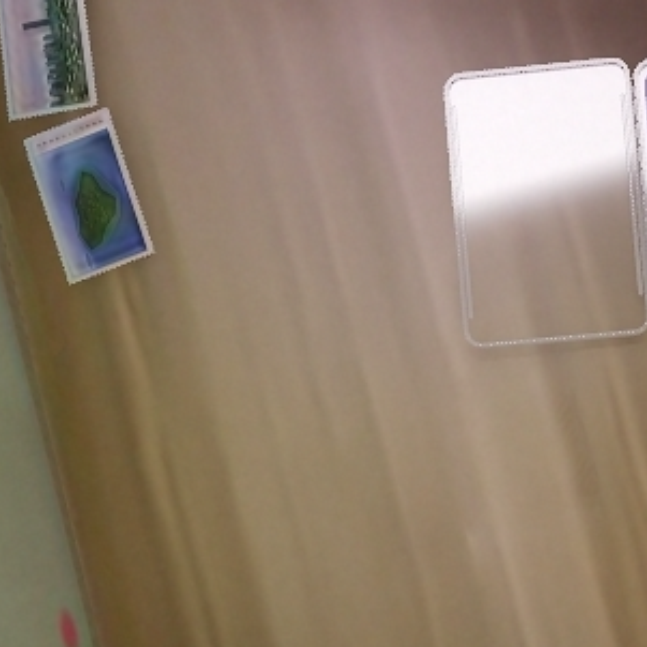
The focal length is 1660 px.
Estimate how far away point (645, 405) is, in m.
0.505
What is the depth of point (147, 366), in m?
0.529
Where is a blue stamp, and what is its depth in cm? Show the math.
Pixel: (108, 218)
Opposite edges: (65, 125), (111, 268)
Span in pixels = sqrt((111 - 65)**2 + (268 - 125)**2) = 150 px
Physical span ~ 5.0 cm
Distance from the camera = focal length * physical span / span in pixels = 1660 * 5.0 / 150 = 55.3 cm
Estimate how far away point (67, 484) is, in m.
0.530
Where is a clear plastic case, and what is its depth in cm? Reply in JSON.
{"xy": [514, 173], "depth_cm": 51.2}
